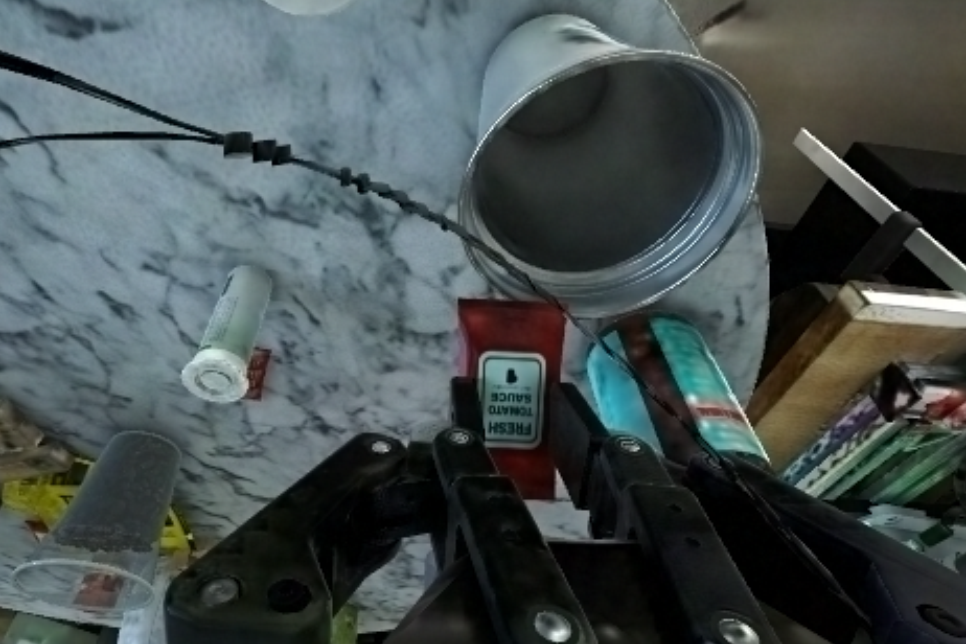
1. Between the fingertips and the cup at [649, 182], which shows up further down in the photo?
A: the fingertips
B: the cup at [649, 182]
A
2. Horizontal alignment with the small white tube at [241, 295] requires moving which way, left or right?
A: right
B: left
B
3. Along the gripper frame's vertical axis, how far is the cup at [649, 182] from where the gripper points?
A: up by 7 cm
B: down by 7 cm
A
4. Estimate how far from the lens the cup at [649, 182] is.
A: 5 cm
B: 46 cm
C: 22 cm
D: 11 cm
C
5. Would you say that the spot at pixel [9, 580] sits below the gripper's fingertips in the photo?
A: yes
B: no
A
